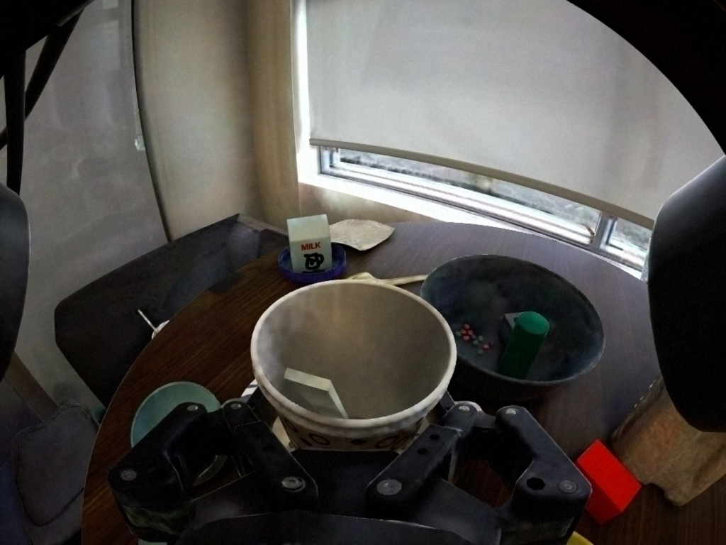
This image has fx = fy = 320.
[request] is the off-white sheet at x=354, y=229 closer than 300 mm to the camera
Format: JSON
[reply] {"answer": false}
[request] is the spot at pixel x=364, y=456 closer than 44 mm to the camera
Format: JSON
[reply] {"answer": false}
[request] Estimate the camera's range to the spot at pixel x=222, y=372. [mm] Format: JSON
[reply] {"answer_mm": 276}
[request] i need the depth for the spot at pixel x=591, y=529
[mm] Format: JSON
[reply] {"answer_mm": 135}
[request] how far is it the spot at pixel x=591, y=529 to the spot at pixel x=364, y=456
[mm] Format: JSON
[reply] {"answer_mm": 212}
